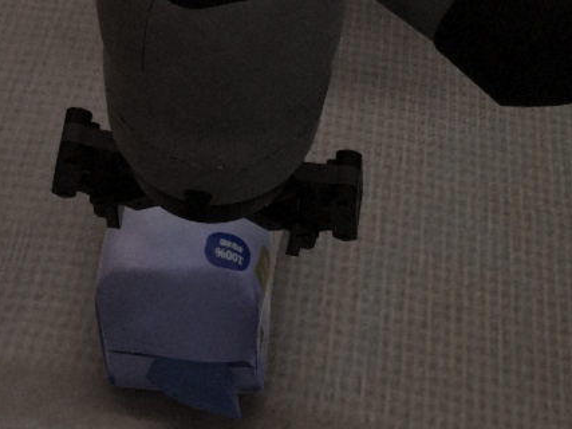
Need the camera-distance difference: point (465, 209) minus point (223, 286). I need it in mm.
205
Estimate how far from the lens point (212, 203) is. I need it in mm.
615
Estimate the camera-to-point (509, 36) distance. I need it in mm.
517
